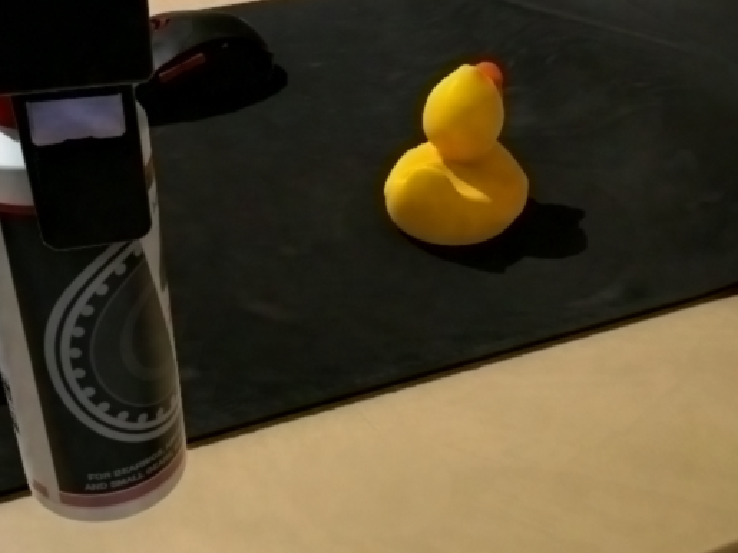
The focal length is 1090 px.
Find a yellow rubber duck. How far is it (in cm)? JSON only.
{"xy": [463, 149], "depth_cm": 47.3}
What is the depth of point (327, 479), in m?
0.372
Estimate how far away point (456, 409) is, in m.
0.402
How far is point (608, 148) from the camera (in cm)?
55.4
